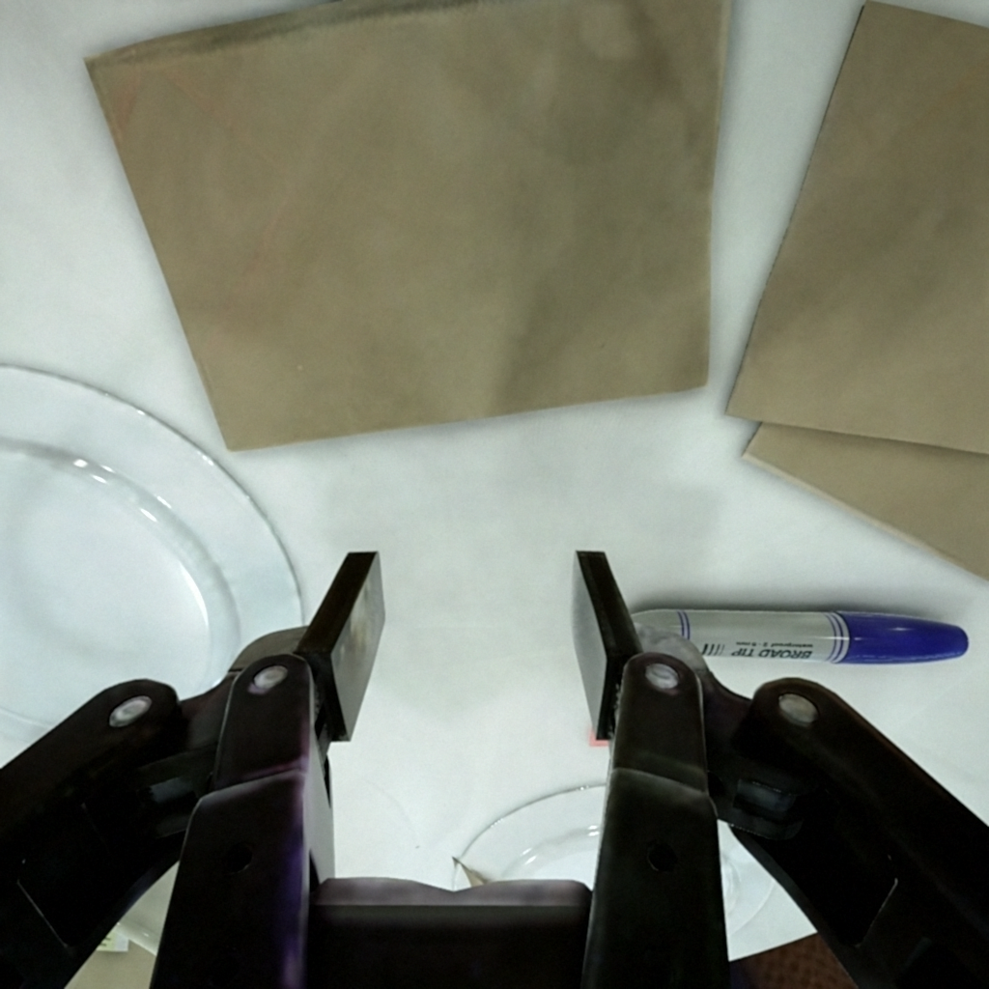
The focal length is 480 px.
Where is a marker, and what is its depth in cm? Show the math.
Pixel: (713, 639)
Edges: (738, 658), (740, 611)
Apparent size = sqrt((740 - 738)**2 + (658 - 611)**2) = 47 px
Real size ~ 1.9 cm
Depth = focal length * real size / apparent size = 480 * 1.9 / 47 = 19.4 cm
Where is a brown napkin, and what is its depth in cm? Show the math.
Pixel: (461, 198)
Edges: (151, 244), (714, 169)
Apparent size = sqrt((714 - 151)**2 + (244 - 169)**2) = 568 px
Real size ~ 16.5 cm
Depth = focal length * real size / apparent size = 480 * 16.5 / 568 = 13.9 cm
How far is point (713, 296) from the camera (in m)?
0.15
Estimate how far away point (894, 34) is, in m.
0.13
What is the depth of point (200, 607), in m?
0.19
